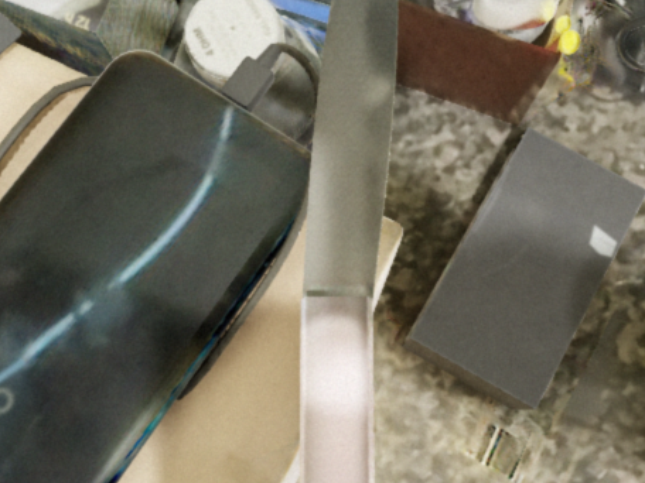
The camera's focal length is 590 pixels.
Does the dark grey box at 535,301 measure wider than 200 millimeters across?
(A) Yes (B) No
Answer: (B)
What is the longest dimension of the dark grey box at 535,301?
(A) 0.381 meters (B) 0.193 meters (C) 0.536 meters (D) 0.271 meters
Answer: (B)
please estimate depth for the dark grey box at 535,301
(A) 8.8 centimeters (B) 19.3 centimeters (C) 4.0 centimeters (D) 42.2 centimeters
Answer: (D)
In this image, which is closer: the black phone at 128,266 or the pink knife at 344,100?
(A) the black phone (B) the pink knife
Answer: (B)
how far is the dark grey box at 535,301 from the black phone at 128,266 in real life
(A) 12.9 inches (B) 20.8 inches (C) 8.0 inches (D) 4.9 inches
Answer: (A)
